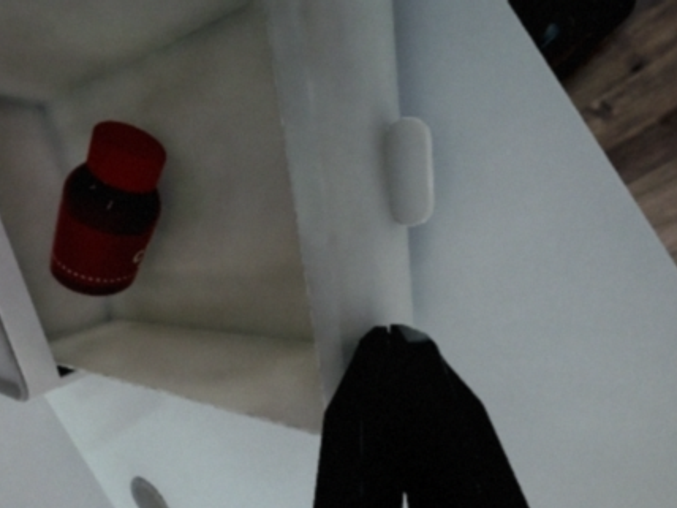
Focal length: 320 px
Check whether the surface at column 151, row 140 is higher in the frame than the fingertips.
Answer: Yes.
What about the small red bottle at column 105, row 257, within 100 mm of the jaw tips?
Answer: No.
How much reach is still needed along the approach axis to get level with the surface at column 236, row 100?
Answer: 81 mm.
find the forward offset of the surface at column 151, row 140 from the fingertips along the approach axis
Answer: 88 mm.
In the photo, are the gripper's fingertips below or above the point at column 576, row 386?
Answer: Above.
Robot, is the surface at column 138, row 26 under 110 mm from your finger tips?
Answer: No.
